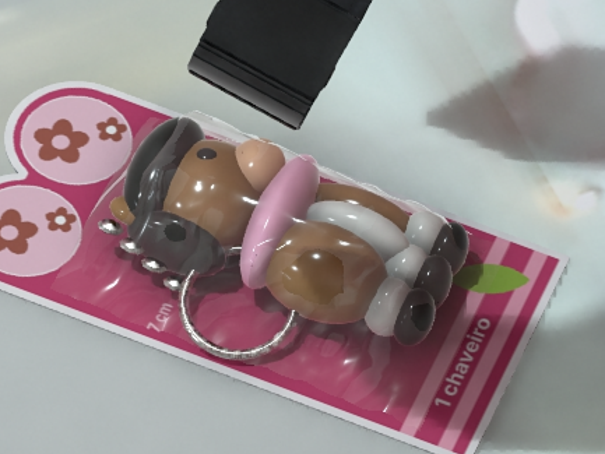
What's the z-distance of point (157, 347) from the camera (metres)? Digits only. 1.21
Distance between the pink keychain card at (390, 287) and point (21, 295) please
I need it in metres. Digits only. 0.08
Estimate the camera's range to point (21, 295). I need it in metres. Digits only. 1.21
